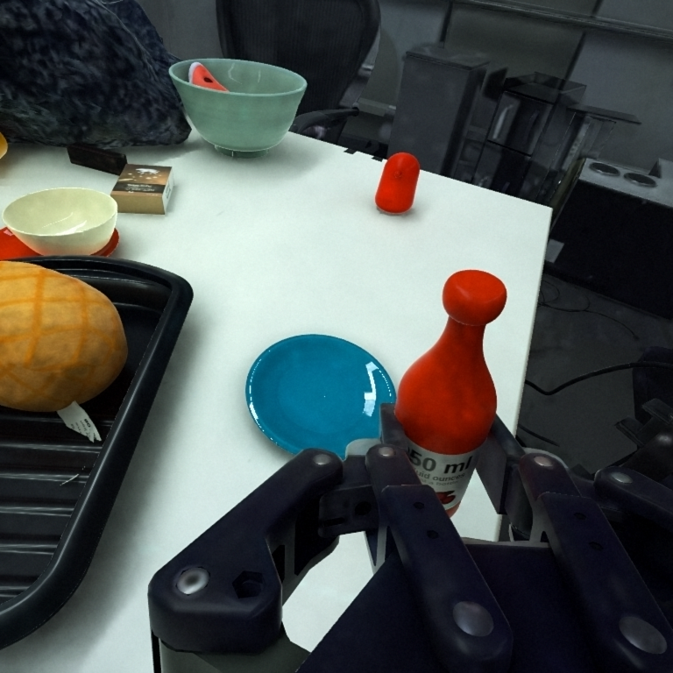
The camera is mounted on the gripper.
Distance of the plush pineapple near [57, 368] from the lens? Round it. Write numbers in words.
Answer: Eight inches.
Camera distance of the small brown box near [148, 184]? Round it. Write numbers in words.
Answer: Seventeen inches.
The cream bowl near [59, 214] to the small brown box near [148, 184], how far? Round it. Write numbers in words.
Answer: Four inches.
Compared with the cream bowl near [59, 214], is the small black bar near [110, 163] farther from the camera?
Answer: Yes.
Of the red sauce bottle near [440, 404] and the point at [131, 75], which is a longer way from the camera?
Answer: The point at [131, 75].
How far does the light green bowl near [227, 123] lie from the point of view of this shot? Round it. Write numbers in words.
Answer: Twenty inches.
